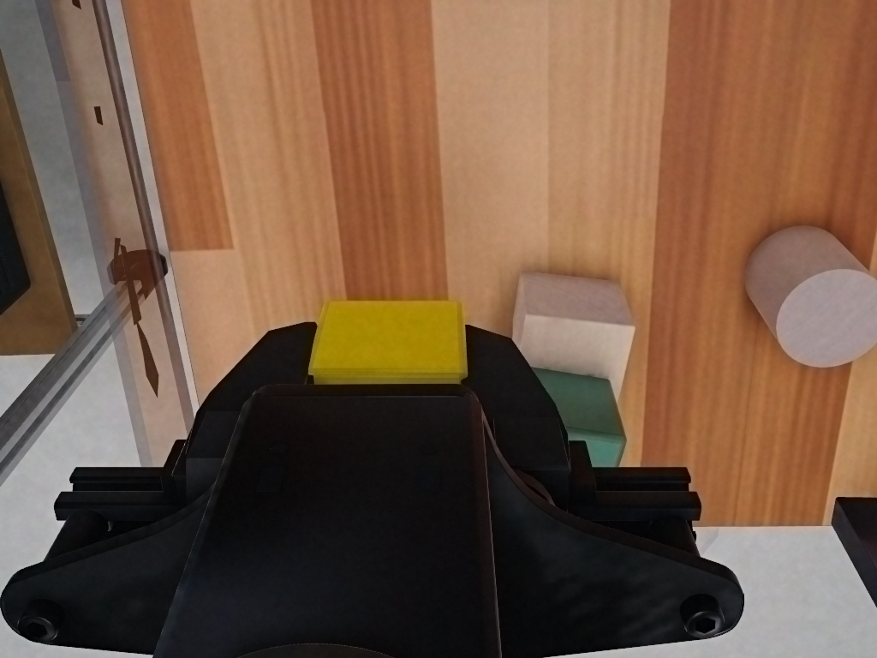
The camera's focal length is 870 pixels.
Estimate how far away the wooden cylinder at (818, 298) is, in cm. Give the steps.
True size ~ 4.0 cm
Edge pixels: (776, 232), (857, 358)
Size in pixels = sqrt((857 - 776)**2 + (358 - 232)**2) = 150 px
Depth = focal length * true size / size in pixels = 870 * 4.0 / 150 = 23.2 cm
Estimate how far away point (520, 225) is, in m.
0.245
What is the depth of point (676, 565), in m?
0.116
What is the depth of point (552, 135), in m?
0.233
